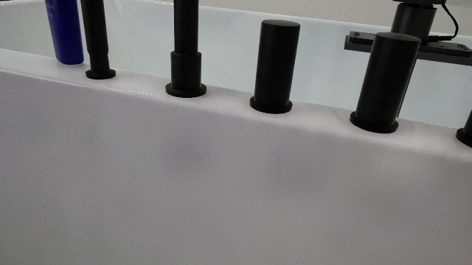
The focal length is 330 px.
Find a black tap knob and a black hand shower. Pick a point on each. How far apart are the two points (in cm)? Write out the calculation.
Black tap knob: pixel (276, 79), depth ~ 31.8 cm
Black hand shower: pixel (97, 30), depth ~ 36.5 cm
Offset across the image ~ 20.1 cm
Depth offset = 36.5 - 31.8 = 4.7 cm
Total distance = sqrt(offset across the image**2 + depth offset**2) = sqrt(20.1**2 + 4.7**2) = 20.6 cm
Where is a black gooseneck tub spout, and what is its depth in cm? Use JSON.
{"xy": [184, 71], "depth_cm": 34.6}
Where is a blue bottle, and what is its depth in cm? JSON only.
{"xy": [63, 28], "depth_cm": 40.1}
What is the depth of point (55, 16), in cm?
39.7
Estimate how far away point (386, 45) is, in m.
0.280
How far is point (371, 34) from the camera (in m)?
0.623
